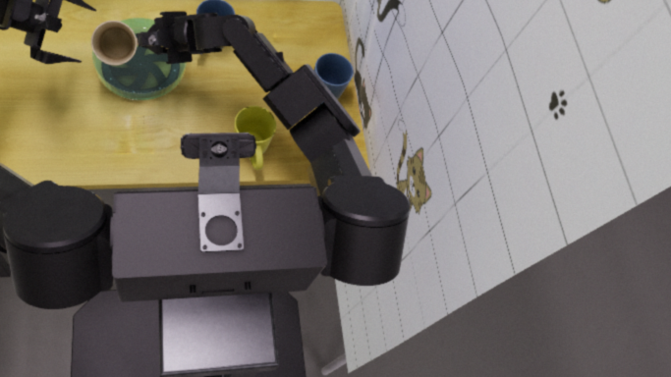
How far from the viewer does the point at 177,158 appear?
1334 millimetres

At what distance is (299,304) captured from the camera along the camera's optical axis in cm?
204.4

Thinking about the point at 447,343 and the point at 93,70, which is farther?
the point at 447,343

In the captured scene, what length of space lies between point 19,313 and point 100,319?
0.368m

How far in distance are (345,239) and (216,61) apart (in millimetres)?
785

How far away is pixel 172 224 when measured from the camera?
763 millimetres

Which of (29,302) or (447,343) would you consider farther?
(447,343)

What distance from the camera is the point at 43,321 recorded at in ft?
6.003

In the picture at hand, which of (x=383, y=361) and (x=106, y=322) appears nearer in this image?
(x=106, y=322)

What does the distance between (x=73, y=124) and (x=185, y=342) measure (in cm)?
69.4

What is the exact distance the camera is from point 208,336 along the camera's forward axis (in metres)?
0.835

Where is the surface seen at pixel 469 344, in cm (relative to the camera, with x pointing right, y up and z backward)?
(43.5, -50.9, -213.5)

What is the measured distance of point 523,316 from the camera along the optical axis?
222.3cm

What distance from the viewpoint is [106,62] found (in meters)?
1.209

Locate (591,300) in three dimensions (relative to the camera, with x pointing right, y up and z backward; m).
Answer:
(0.898, -0.393, -2.314)

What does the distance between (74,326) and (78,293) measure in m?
0.963

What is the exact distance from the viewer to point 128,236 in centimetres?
74.4
